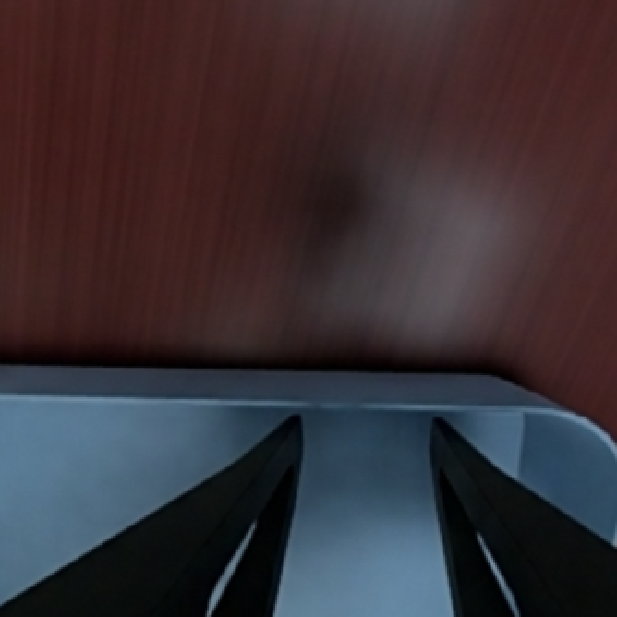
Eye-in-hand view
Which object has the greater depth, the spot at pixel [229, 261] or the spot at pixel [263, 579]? spot at pixel [229, 261]
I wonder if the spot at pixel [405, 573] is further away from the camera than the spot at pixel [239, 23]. Yes.
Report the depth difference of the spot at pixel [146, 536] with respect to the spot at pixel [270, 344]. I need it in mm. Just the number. -74
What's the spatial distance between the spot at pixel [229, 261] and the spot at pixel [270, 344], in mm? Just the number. 33
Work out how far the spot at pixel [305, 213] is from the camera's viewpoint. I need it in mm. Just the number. 118
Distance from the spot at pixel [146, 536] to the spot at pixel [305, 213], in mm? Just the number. 94
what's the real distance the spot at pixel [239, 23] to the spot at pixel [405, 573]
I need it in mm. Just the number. 207
